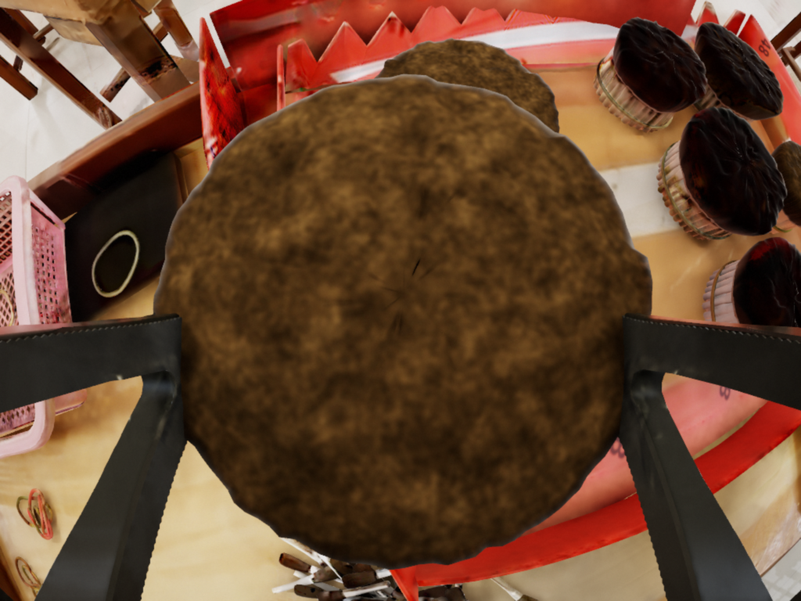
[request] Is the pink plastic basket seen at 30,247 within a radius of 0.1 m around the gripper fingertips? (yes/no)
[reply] No.
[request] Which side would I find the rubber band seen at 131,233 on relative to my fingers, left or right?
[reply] left
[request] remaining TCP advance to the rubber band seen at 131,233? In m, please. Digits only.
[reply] 0.149
